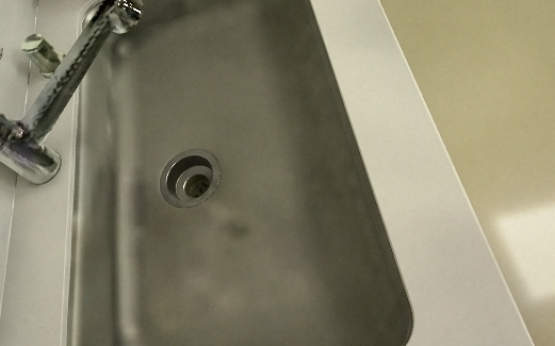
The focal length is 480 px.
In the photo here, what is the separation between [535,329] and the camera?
4.086 ft

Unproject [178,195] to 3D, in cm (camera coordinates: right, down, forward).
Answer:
(-18.2, 4.0, 86.6)

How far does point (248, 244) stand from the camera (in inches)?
29.55

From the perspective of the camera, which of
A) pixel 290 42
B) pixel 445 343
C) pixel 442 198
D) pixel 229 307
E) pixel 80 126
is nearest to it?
pixel 445 343

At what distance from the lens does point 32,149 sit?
0.664 m

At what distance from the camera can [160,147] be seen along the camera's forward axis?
0.875m

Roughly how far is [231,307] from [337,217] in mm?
205

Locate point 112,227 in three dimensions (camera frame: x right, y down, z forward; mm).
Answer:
(-270, 88, 769)

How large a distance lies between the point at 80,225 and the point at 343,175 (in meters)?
0.403

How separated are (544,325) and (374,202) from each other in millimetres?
889

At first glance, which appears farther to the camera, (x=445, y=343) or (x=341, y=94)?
(x=341, y=94)

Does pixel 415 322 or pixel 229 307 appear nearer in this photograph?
pixel 415 322

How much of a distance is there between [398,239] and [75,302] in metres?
0.425

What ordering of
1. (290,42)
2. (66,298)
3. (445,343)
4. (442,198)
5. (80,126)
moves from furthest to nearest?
(290,42), (80,126), (66,298), (442,198), (445,343)

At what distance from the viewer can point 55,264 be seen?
64.6cm

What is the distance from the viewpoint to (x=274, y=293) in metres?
0.706

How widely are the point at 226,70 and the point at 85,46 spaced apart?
13.69 inches

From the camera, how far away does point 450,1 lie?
1747mm

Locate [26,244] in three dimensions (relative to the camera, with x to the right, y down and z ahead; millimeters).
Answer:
(-362, 103, 671)

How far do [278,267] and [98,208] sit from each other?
295 mm

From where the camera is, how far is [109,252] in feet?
2.420

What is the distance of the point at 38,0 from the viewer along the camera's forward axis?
36.55 inches

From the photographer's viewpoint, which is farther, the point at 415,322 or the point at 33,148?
the point at 33,148
